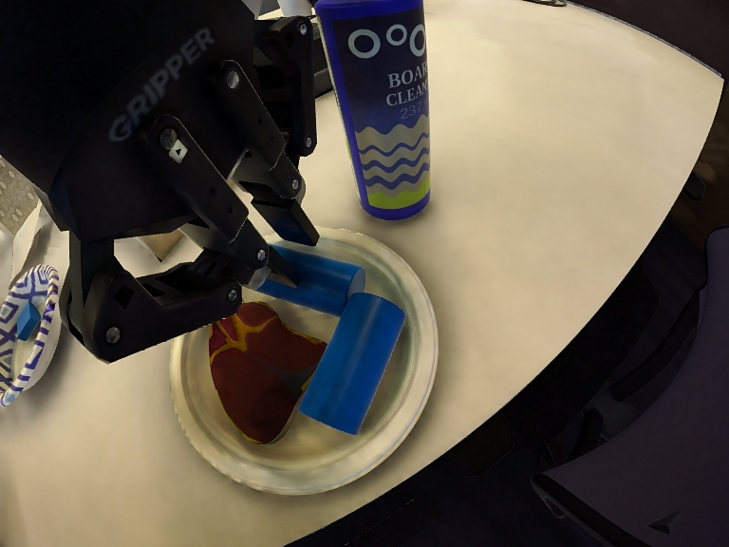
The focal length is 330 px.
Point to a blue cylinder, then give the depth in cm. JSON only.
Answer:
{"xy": [357, 371], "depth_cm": 13.0}

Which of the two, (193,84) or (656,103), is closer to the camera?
(193,84)

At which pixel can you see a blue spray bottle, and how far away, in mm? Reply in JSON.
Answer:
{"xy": [393, 97], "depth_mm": 137}

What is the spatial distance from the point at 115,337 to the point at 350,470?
0.347ft

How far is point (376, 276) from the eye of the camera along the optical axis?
180 mm

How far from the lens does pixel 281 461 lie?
5.21 inches

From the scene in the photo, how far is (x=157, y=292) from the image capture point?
8.7 centimetres

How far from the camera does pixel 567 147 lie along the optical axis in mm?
236

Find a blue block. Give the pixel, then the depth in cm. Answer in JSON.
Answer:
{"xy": [30, 322], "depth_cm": 20.1}

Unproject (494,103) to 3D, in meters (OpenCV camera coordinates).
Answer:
(0.133, -0.175, 0.286)

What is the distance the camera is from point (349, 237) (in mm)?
190

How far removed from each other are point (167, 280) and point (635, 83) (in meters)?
0.593

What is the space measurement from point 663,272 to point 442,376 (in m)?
1.349

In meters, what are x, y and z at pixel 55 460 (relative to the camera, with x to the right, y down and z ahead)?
(-0.243, 0.147, 0.143)

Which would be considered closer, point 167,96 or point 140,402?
point 167,96

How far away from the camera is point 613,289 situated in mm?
162

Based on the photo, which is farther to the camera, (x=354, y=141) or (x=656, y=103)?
(x=656, y=103)

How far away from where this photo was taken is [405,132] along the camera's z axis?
0.156 meters

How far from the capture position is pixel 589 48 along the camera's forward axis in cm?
38.4

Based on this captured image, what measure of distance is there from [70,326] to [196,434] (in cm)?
10.0
